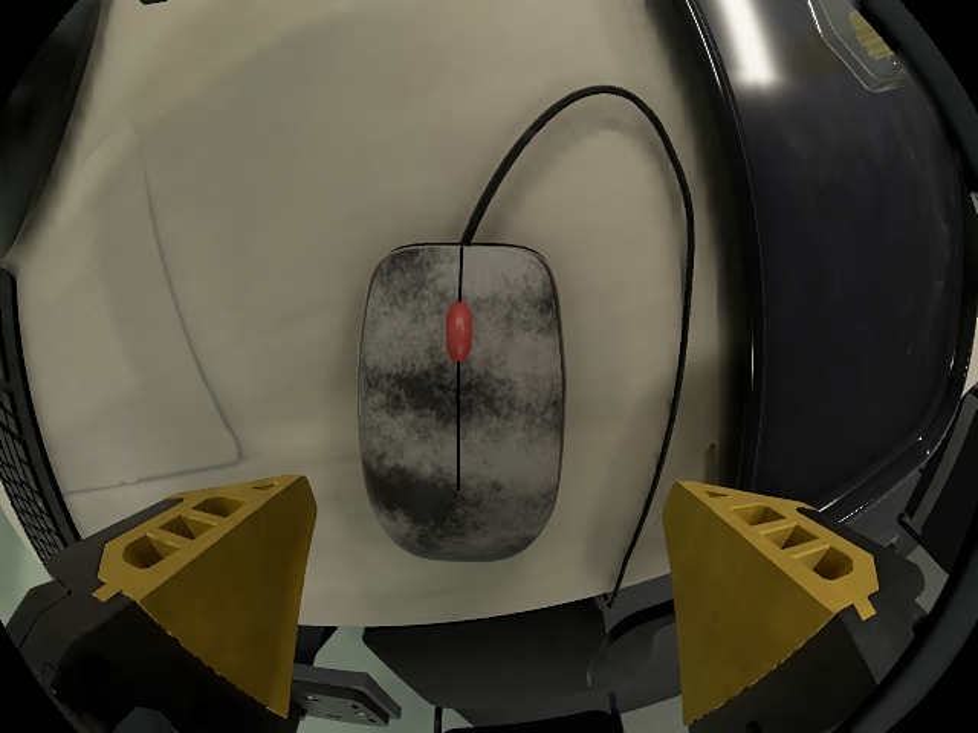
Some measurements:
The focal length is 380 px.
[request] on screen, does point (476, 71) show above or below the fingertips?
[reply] above
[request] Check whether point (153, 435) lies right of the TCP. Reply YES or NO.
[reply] NO
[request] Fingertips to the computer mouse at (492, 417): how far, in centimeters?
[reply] 2.2 cm
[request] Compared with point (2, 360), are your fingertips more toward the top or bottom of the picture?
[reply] bottom
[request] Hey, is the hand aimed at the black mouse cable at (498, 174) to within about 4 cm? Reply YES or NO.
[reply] NO
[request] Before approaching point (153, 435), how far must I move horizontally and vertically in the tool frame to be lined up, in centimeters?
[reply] left 15.8 cm / down 1.5 cm
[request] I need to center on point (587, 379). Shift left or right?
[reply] right
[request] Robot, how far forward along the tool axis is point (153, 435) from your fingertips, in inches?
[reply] 1.1 in
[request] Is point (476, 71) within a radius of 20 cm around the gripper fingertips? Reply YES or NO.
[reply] YES
